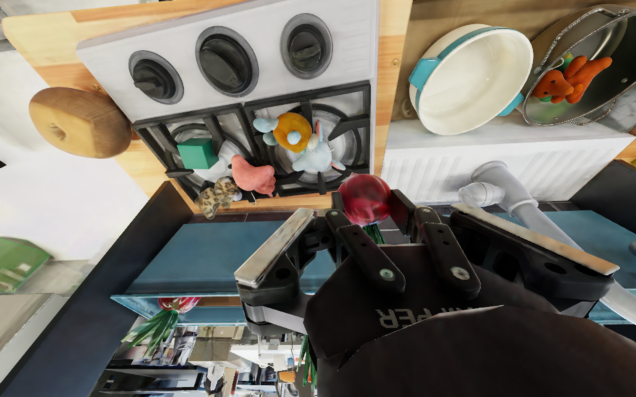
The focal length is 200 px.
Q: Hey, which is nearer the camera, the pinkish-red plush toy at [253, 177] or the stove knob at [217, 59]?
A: The stove knob.
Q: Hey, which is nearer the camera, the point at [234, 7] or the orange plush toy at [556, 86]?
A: The point at [234, 7].
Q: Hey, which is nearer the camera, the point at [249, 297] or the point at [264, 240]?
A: The point at [249, 297].
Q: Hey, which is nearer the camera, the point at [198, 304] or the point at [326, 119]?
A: The point at [326, 119].
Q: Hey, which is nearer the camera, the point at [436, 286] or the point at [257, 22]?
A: The point at [436, 286].
